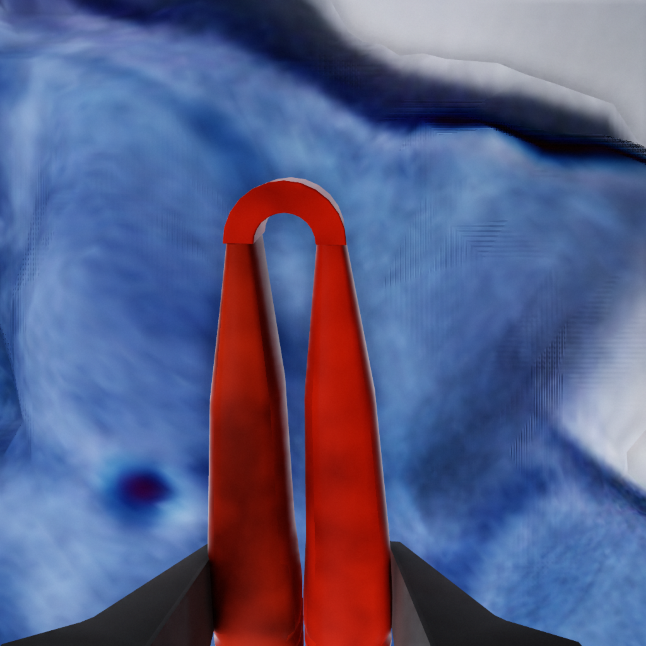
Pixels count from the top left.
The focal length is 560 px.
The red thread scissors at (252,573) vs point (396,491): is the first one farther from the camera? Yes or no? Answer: no
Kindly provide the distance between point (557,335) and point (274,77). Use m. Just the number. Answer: 0.051
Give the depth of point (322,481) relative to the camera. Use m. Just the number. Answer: 0.064
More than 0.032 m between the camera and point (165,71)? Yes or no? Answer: yes
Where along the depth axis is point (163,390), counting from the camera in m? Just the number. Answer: 0.071
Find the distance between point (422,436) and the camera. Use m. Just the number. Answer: 0.087
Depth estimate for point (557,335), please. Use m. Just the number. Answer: 0.074
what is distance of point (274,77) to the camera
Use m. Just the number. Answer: 0.075
